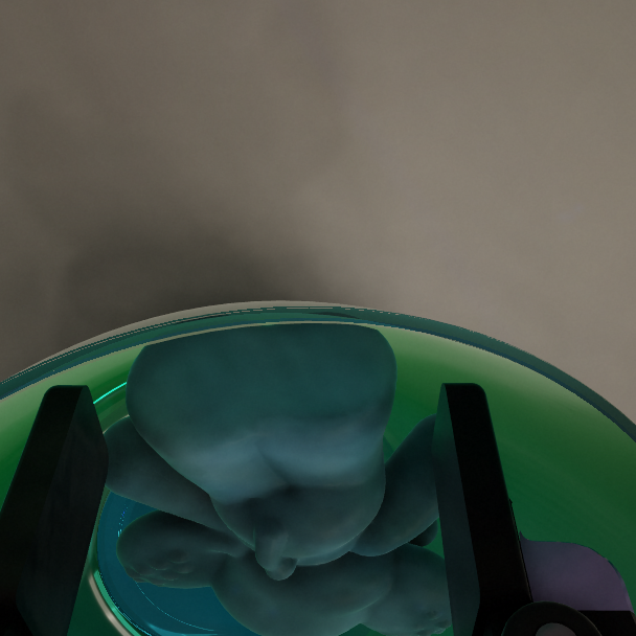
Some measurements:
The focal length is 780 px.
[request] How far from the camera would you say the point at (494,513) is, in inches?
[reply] Roughly 4.0 in
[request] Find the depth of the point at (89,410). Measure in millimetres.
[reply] Roughly 124 mm
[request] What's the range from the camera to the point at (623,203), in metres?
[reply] Roughly 0.189 m
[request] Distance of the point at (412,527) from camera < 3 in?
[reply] No
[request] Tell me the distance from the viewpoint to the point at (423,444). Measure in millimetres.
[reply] Roughly 144 mm
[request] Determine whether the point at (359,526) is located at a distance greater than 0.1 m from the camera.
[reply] Yes
